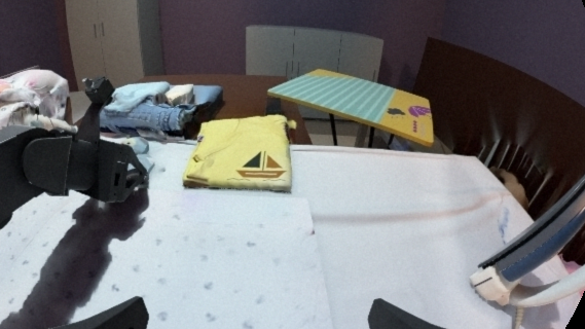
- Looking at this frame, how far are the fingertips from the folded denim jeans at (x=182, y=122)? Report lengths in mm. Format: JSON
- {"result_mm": 376}
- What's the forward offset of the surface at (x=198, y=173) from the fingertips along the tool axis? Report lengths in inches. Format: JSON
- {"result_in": 9.4}
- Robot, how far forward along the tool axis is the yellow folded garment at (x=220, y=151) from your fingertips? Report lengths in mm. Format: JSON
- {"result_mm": 292}
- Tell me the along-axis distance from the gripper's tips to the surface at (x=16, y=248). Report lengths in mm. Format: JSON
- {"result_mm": 83}
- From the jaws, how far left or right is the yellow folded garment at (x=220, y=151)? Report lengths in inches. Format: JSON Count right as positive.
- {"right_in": -2.5}
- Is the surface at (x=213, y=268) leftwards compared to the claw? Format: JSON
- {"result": true}
